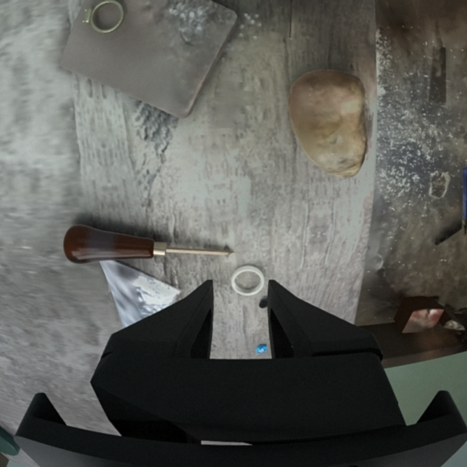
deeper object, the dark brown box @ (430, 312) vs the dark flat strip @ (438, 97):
dark brown box
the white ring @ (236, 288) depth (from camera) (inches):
8
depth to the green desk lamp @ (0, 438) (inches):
13
